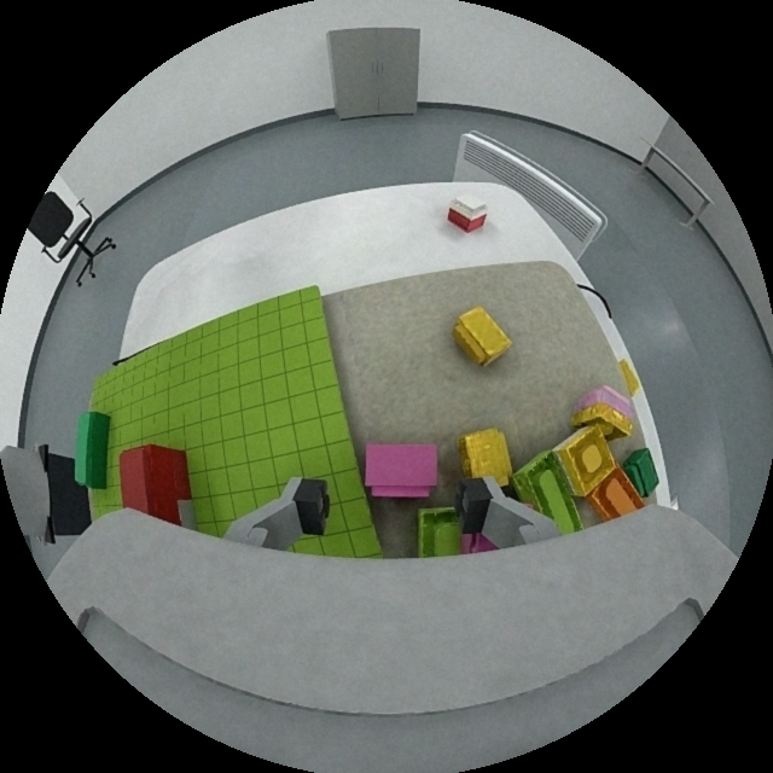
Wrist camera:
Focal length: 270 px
How far away along the pointing direction is the pink toy brick seen at (388, 461) from the gripper fingertips (inches)? Leave out the unit.
Answer: 0.5
Report fingertip-to-green toy brick seen at (92, 439) range. (in inches) Leave out the unit.
Answer: 9.5
Is the yellow toy brick seen at (477, 323) leftward or rightward of the gripper?
Answer: right
Wrist camera view: which way, up or down, to aim the gripper at the yellow toy brick seen at (477, 323)?
Answer: up
Is the pointing axis of your fingers within 0.72 inches of the pink toy brick seen at (388, 461)?
Answer: Yes.
Distance from the end of the fingers to the toy brick seen at (603, 406), please. (in inches) Leave out the unit.
Answer: 5.1
You're trying to reach the spot at pixel (518, 439). Move left or right?
Answer: right
In the wrist view, how should the gripper be shifted to sit in line with the spot at pixel (476, 320) (inches)? Leave out the unit. Count right and down as positive.
Answer: (2.1, -2.7)
